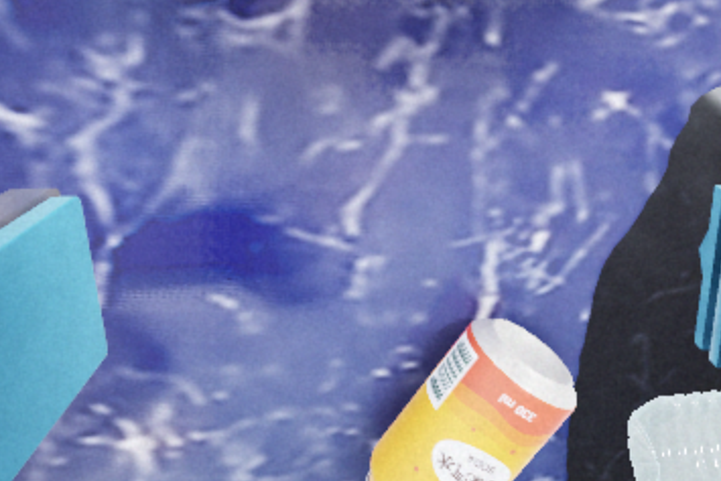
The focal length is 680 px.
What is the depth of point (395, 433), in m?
0.36
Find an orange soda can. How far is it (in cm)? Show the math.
Location: (490, 398)
Opposite edges: (416, 392), (513, 476)
Size in pixels = √((513 - 416)² + (476 - 392)²) = 128 px
True size ≈ 6.3 cm
Distance from the camera = focal length · true size / size in pixels = 680 · 6.3 / 128 = 33.5 cm
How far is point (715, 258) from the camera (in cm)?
7.8
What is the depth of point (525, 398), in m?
0.32
